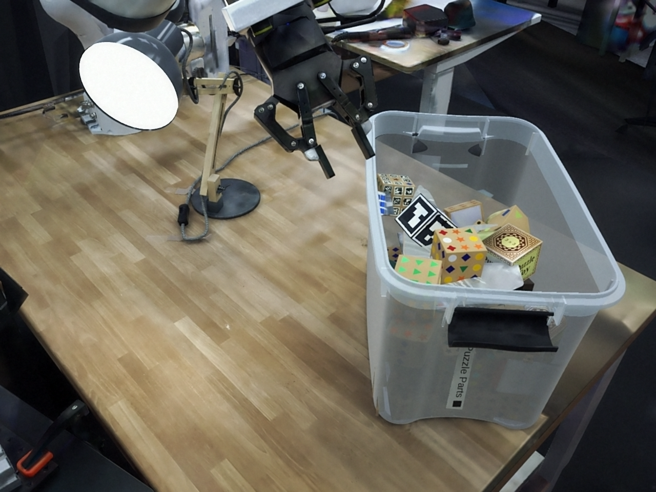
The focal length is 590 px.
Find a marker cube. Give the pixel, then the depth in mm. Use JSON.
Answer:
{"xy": [410, 221], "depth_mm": 877}

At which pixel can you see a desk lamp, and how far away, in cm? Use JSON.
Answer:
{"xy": [134, 63], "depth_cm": 88.1}

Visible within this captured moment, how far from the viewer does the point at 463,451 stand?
0.824m

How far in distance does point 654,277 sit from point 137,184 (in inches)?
75.00

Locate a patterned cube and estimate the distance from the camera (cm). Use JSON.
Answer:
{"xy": [468, 258], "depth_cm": 78.4}

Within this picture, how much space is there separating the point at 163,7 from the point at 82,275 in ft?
2.094

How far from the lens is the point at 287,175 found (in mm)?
1371

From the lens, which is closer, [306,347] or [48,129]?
[306,347]

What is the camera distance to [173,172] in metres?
1.369

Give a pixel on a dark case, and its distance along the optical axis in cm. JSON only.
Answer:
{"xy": [425, 24], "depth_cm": 186.3}

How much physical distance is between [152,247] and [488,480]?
2.420 ft

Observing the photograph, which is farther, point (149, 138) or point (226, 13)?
point (149, 138)

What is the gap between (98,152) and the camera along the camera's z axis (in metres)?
1.434

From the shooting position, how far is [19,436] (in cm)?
82.1

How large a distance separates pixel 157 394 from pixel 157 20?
538 millimetres

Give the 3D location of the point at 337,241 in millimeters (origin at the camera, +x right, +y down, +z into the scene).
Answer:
(19, -10, 1185)

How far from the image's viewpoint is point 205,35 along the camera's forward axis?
128.5cm

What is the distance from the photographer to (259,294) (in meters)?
1.059

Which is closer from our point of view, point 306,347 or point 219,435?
point 219,435

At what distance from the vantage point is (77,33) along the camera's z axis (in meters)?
1.343

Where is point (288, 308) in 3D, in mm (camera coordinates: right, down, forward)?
(-70, 109, 1035)
